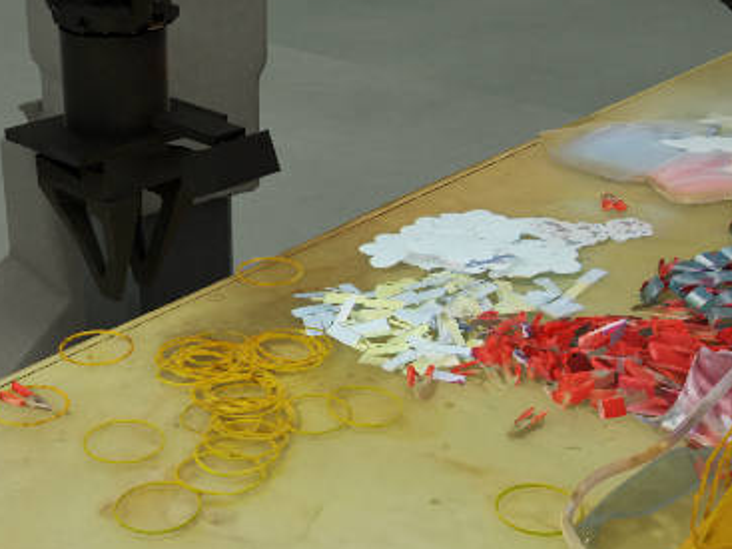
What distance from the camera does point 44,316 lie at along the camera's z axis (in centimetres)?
157.6

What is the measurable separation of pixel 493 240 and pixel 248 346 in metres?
0.250

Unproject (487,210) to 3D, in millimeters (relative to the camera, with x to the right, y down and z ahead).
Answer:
(96, -50, 1123)

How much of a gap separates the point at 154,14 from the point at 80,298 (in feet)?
2.960

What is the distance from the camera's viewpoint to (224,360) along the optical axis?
0.874 meters

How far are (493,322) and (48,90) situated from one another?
2.097 feet

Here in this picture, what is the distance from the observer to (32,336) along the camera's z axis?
1561 mm

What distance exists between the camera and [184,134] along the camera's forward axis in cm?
71.6

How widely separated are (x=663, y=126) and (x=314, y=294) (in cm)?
46.9

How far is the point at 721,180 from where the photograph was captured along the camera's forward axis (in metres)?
1.158

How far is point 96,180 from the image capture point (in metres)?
0.733

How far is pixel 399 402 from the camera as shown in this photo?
0.838 m

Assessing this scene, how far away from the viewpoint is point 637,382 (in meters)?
0.841

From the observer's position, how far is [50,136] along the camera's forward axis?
742 millimetres

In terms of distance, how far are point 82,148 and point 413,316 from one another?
282 mm

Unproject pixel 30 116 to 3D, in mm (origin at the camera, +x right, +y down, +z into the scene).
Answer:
(-388, -182, 1629)

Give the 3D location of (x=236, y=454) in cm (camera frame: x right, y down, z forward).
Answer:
(-7.2, 10.0, 78.0)
